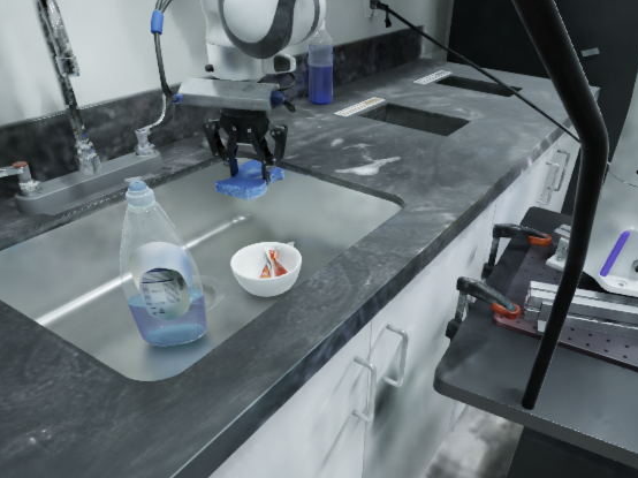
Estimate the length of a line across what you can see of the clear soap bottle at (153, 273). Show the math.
Real size ≈ 10.1 cm
Endpoints: (121, 280), (196, 265)
Size in pixels = √((196 − 121)² + (280 − 265)²) = 76 px
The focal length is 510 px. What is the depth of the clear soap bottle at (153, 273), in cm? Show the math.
Distance from the camera = focal length × real size / size in pixels = 510 × 10.1 / 76 = 67.8 cm
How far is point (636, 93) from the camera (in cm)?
66.5
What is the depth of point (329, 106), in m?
1.253
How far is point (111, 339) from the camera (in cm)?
76.2
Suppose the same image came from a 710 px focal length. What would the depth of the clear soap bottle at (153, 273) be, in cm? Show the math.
Distance from the camera = focal length × real size / size in pixels = 710 × 10.1 / 76 = 94.4 cm
